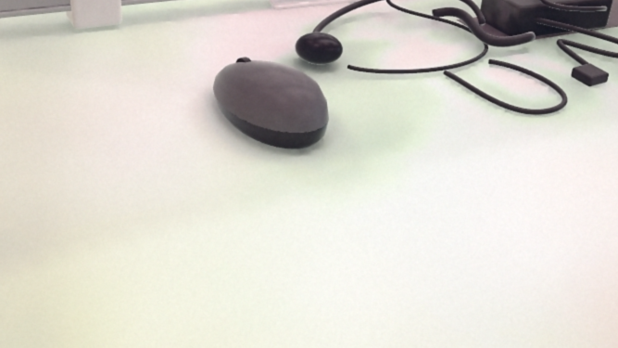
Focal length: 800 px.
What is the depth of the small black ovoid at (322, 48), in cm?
63.0
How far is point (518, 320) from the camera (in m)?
0.397
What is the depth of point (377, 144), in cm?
54.0
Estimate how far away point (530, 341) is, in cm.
38.5
